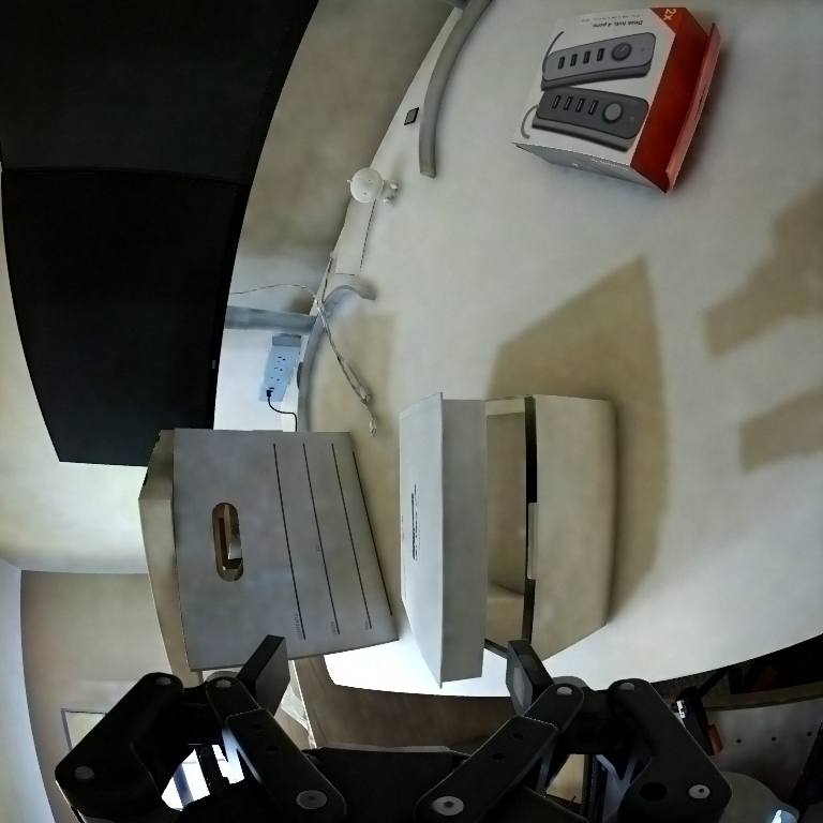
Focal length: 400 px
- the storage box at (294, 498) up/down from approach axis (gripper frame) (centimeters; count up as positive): 2
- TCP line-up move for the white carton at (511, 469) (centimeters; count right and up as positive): 8, 7
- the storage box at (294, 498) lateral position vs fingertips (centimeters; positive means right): -15
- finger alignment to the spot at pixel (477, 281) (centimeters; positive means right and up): 7, 24
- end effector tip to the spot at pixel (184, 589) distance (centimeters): 36
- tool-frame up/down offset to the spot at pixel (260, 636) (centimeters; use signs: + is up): -13
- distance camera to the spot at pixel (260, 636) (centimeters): 39
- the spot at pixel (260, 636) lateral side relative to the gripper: left
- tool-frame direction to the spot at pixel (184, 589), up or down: down
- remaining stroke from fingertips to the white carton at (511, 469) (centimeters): 15
